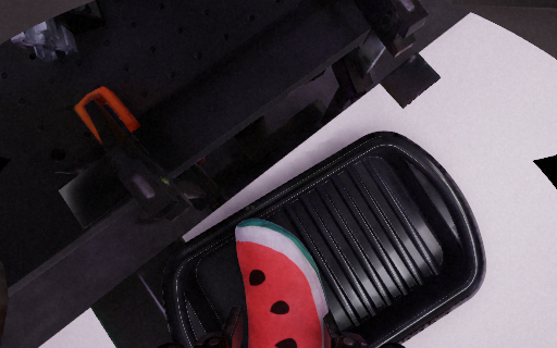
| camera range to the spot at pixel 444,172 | 19.4 cm |
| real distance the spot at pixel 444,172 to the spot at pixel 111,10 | 29.5 cm |
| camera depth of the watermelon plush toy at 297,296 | 14.0 cm |
